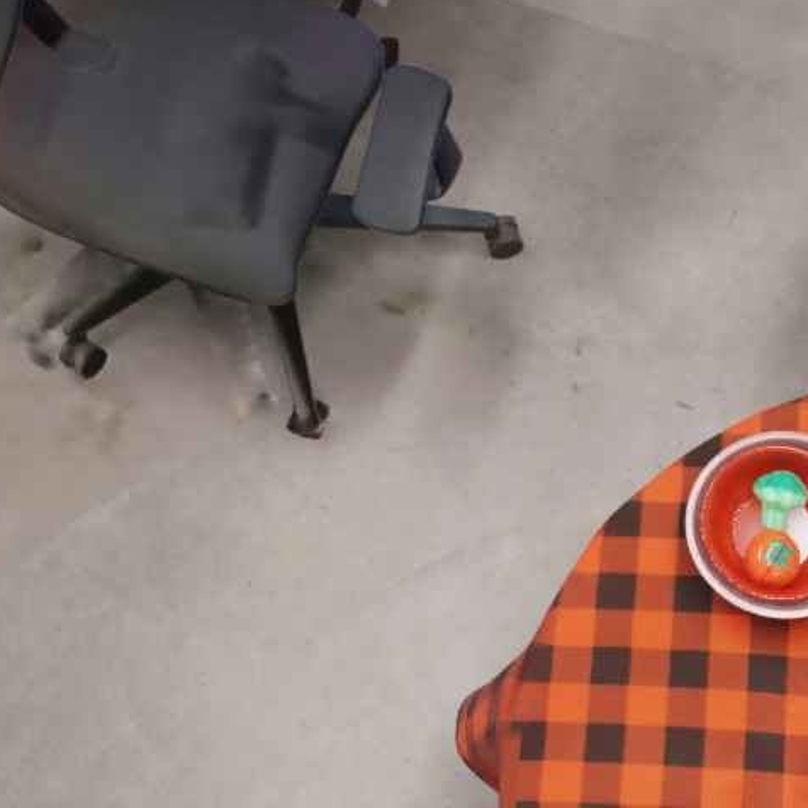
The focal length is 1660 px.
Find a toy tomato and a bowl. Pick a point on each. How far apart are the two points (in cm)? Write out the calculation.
Toy tomato: at (757, 559), depth ~ 171.0 cm
Bowl: at (737, 598), depth ~ 167.2 cm
Gap in the image plane ~ 4.3 cm
Depth gap = 171.0 - 167.2 = 3.8 cm
Total distance = sqrt(gap in the image plane**2 + depth gap**2) = sqrt(4.3**2 + 3.8**2) = 5.7 cm
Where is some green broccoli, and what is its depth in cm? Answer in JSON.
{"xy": [781, 489], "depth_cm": 172.4}
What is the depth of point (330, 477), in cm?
263.2
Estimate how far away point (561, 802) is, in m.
1.69
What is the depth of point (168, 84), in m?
2.38
